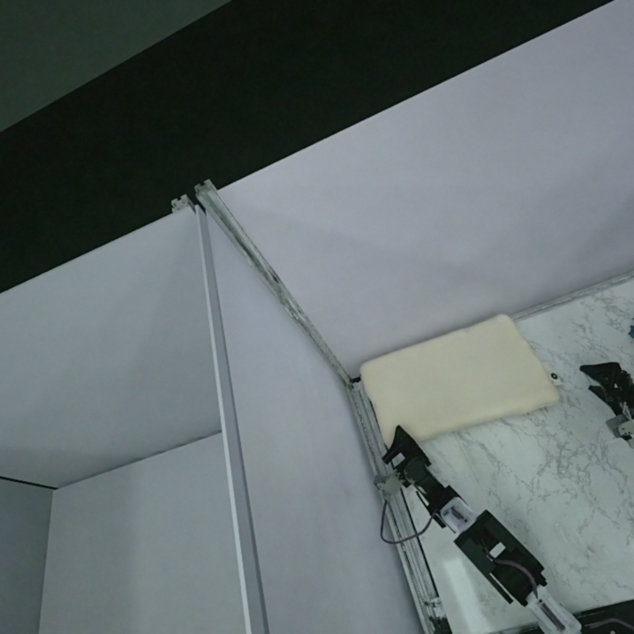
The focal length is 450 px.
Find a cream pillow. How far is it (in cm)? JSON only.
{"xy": [467, 368], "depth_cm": 130.1}
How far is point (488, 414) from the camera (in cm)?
122.8
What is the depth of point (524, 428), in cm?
123.5
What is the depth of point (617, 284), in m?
1.344
